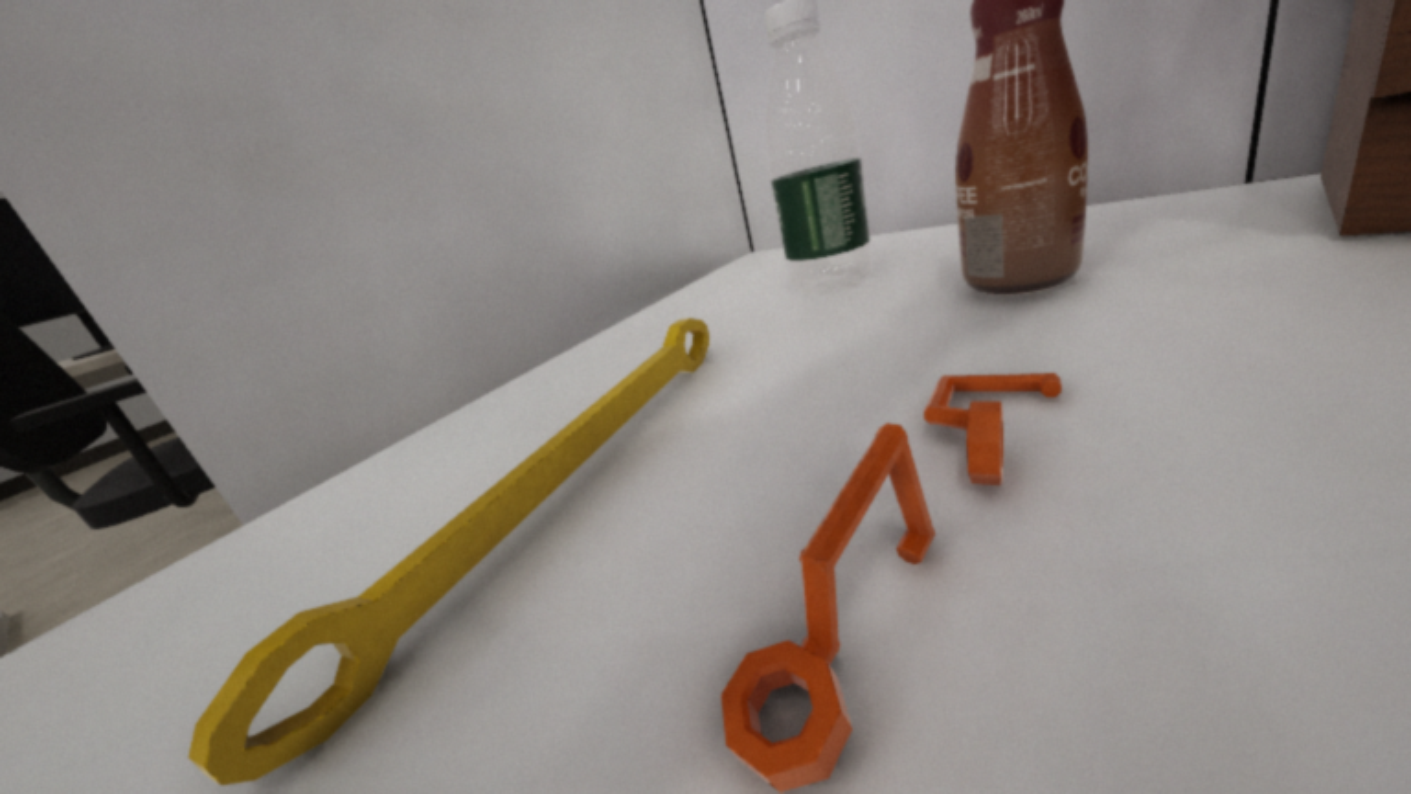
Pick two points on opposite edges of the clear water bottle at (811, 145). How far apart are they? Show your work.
Actual span ~ 5.7 cm
Endpoints: (766, 152), (857, 140)
Span in pixels = sqrt((857 - 766)**2 + (152 - 140)**2) = 92 px
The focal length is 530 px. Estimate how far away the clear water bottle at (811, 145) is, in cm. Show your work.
Depth = focal length * actual span / span in pixels = 530 * 5.7 / 92 = 32.8 cm
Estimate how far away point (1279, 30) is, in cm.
33.4
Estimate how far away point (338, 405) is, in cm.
31.2
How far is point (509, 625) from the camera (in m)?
0.150
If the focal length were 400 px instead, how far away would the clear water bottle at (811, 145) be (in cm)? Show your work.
Depth = focal length * actual span / span in pixels = 400 * 5.7 / 92 = 24.8 cm
